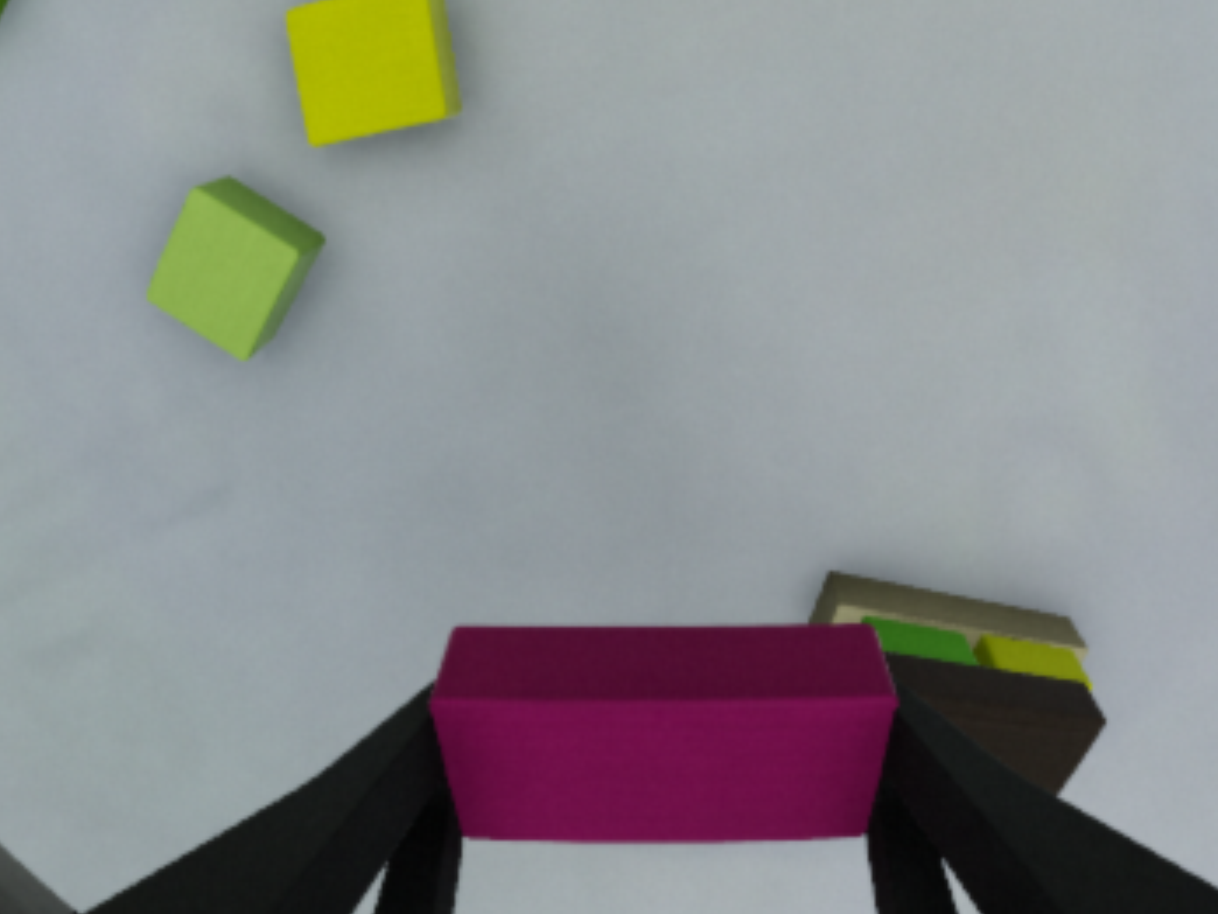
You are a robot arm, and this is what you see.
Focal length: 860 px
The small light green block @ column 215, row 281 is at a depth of 15.5 centimeters.
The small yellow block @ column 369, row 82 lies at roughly 13.8 centimeters from the camera.
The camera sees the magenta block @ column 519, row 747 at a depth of 10.2 centimeters.
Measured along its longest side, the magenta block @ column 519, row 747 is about 5.5 centimeters.
